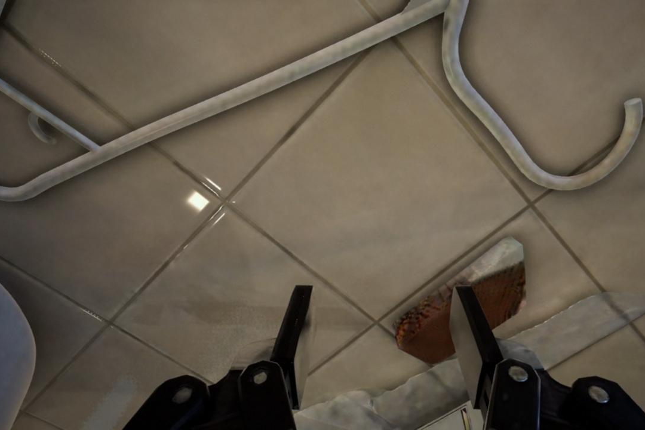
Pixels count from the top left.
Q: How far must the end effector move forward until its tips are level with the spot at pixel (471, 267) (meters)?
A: The spot at pixel (471, 267) is 0.050 meters ahead.
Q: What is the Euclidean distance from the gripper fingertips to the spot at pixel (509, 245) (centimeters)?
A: About 8.0 centimeters straight-line.
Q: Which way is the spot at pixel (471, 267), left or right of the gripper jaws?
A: It's right for the spot at pixel (471, 267).
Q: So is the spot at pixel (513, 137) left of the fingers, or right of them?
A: Confirmed: right.
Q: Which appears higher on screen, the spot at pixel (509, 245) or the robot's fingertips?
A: The spot at pixel (509, 245) is higher in the camera image.
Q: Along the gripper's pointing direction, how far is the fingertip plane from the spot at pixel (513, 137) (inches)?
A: 2.0 inches from the fingertips.
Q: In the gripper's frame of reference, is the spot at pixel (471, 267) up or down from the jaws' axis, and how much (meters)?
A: Shift 0.019 meters down.
